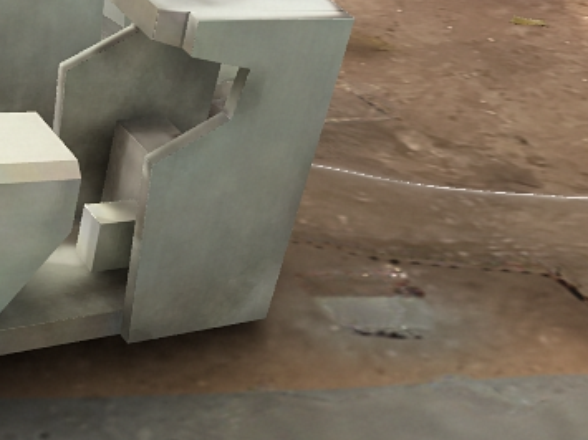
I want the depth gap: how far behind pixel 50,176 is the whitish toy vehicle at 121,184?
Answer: 9.8 cm behind.
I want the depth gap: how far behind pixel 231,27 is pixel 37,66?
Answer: 22.6 cm behind.
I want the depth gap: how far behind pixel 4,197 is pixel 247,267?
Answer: 8.2 cm behind.
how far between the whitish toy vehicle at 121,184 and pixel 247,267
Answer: roughly 7.9 cm
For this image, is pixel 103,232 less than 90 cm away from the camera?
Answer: Yes
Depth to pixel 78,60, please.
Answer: The depth is 58.8 cm.
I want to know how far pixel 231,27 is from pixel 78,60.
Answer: About 10.9 cm apart.
